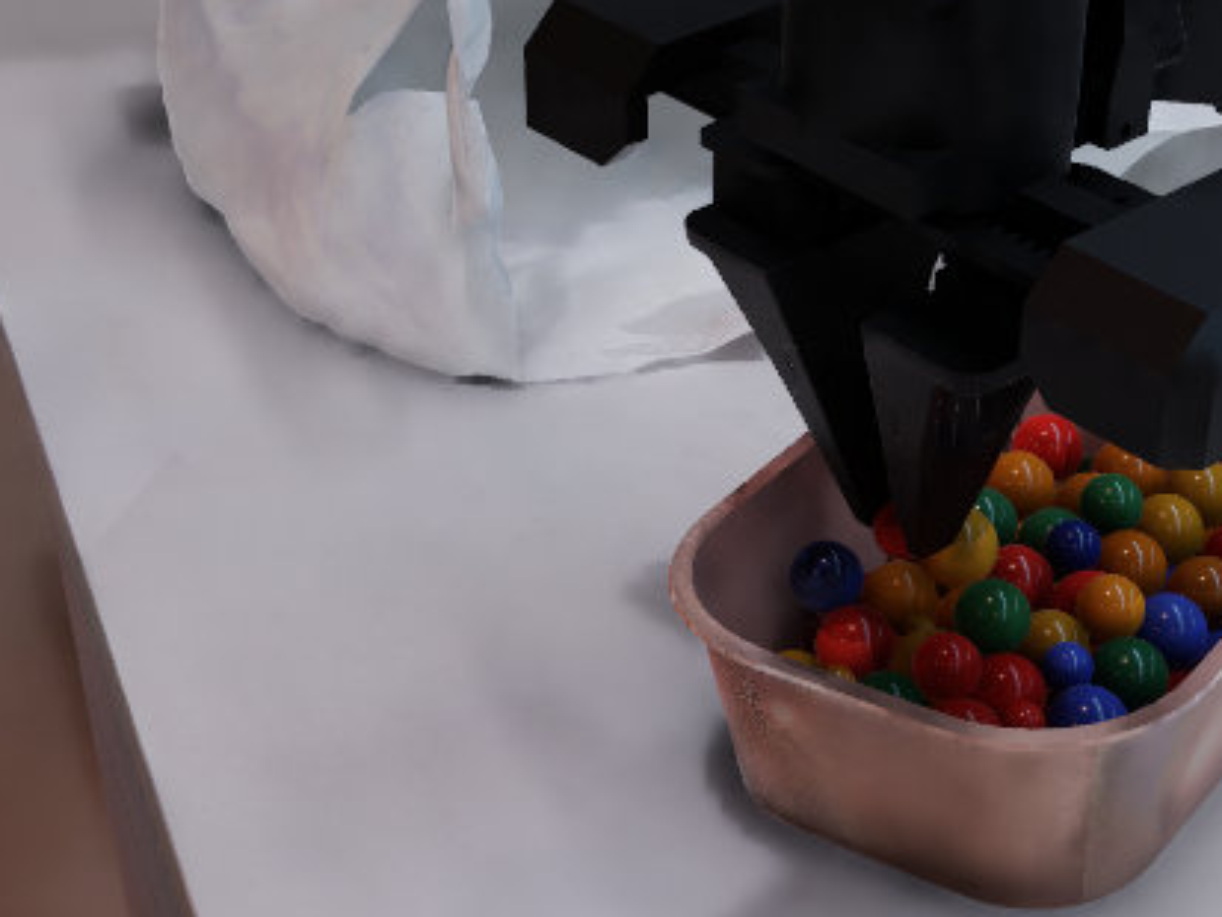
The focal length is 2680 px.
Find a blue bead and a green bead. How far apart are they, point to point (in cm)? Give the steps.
Blue bead: pixel (815, 569), depth ≈ 59.0 cm
Green bead: pixel (1111, 492), depth ≈ 60.2 cm
Gap across the image ≈ 6.9 cm
Depth gap = 60.2 − 59.0 = 1.2 cm
Distance = √(gap across the image² + depth gap²) = √(6.9² + 1.2²) = 7.0 cm
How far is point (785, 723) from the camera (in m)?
0.546
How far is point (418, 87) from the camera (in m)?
0.913
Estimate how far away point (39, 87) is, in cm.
93.1
